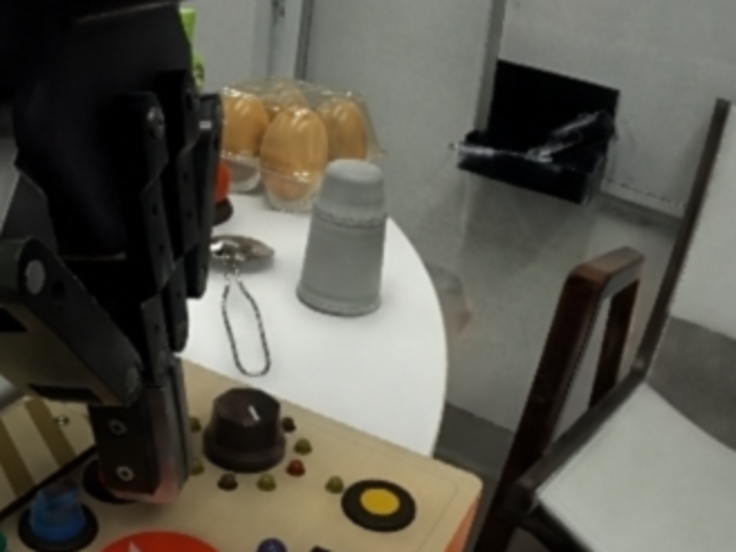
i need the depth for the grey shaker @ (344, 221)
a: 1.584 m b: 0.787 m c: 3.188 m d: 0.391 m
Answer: d
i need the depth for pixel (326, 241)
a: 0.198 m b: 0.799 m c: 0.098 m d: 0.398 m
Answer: d
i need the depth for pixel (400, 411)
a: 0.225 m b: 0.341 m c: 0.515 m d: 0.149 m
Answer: b
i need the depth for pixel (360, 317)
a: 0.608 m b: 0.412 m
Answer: b
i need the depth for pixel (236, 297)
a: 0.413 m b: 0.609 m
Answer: a
